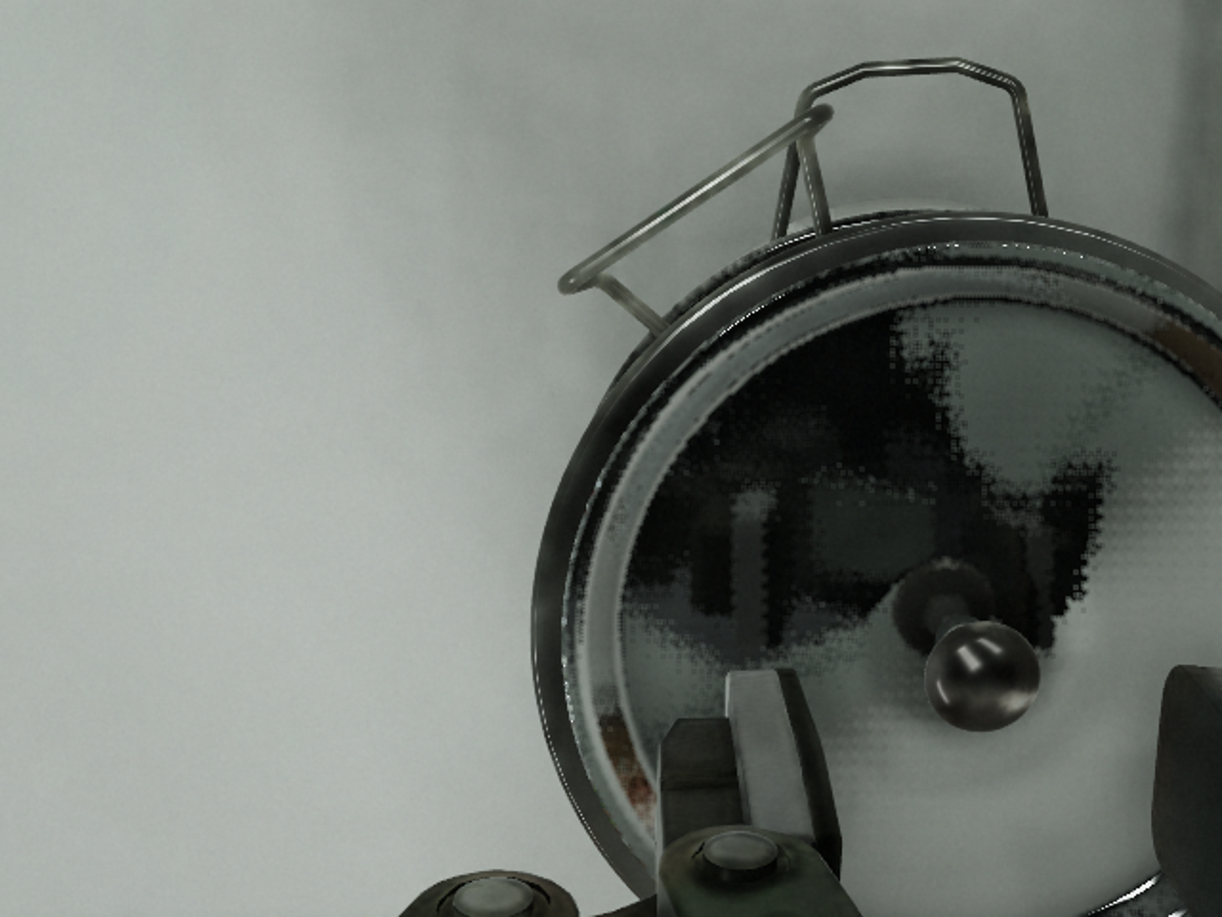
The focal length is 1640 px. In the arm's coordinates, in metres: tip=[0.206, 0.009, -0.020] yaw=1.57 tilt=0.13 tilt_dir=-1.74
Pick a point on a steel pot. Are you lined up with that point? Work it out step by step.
Steel pot: at (816, 90)
Spot straight below the gripper: (963, 708)
Error right in the image ≈ -0.020 m
Error up in the image ≈ 0.065 m
Image right, in the arm's axes = (cos(yaw), sin(yaw)) = (cos(1.57), sin(1.57)) = (0.001, 1.000)
Image up, in the arm's axes = (-sin(yaw), cos(yaw)) = (-1.000, 0.001)
Move = error right · image right + error up · image up = -0.020 · (0.001, 1.000) + 0.065 · (-1.000, 0.001) = (-0.065, -0.020) m
Goal = tip + move = (0.206, 0.009) + (-0.065, -0.020) = (0.141, -0.011) m
Distance to move = √((-0.065)² + (-0.020)²) = 0.068 m
Lined up (within 0.02 m)? 0.068 ≥ 0.02, so no
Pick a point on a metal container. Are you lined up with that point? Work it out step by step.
Metal container: at (806, 258)
Spot straight below the gripper: (963, 708)
Error right in the image ≈ -0.019 m
Error up in the image ≈ 0.048 m
Image right, in the arm's axes = (cos(yaw), sin(yaw)) = (cos(1.57), sin(1.57)) = (0.001, 1.000)
Image up, in the arm's axes = (-sin(yaw), cos(yaw)) = (-1.000, 0.001)
Move = error right · image right + error up · image up = -0.019 · (0.001, 1.000) + 0.048 · (-1.000, 0.001) = (-0.048, -0.019) m
Goal = tip + move = (0.206, 0.009) + (-0.048, -0.019) = (0.158, -0.010) m
Distance to move = √((-0.048)² + (-0.019)²) = 0.052 m
Lined up (within 0.02 m)? 0.052 ≥ 0.02, so no
